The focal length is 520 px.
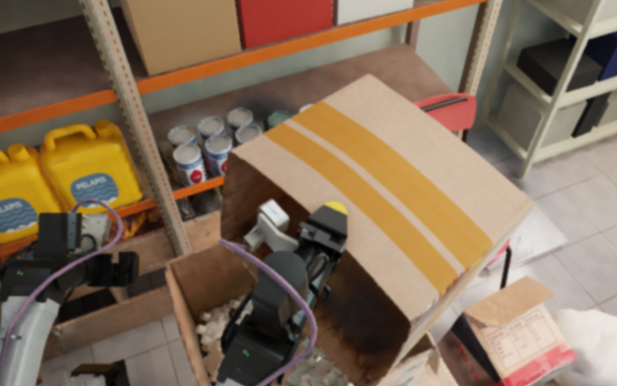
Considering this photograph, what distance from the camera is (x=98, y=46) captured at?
4.200 ft

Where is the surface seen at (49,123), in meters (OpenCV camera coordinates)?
(-0.965, -0.258, 1.951)

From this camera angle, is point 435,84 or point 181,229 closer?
point 181,229

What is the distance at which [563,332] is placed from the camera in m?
2.029

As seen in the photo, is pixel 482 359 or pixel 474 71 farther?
pixel 474 71

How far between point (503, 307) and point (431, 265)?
109.9 cm

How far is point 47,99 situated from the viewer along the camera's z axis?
4.591ft

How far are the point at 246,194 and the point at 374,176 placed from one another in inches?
11.95

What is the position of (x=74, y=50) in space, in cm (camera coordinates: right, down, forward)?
(-68.7, -41.9, 154.4)

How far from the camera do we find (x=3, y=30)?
1.662 m

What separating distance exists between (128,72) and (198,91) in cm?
76.1

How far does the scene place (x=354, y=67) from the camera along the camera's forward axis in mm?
2191

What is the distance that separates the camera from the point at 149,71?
4.698 ft

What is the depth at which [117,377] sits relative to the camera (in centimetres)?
98.0

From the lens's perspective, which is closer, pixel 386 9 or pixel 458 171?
pixel 458 171

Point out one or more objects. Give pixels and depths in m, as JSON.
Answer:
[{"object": "jerry can", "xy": [69, 158], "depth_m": 1.508}, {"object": "white cylindrical can", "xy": [180, 133], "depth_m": 1.781}, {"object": "white junction box", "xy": [215, 327], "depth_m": 1.351}, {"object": "cardboard box", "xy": [488, 359], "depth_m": 1.688}]

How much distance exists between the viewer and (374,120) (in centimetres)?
90.7

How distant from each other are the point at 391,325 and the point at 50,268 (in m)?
0.626
